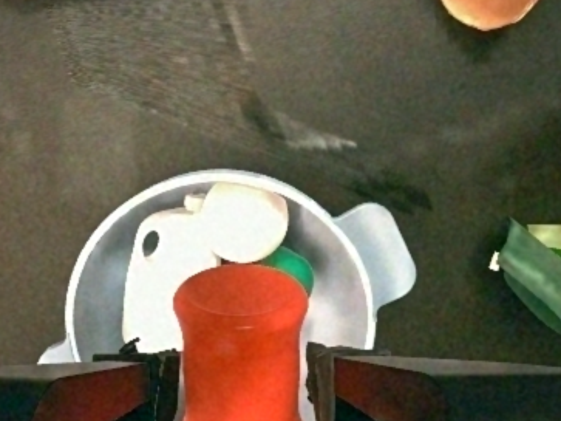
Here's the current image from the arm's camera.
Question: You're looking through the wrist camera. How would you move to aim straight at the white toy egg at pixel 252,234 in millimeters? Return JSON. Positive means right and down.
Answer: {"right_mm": 4, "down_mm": -19}

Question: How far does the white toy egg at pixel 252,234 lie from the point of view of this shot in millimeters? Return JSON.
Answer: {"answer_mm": 199}

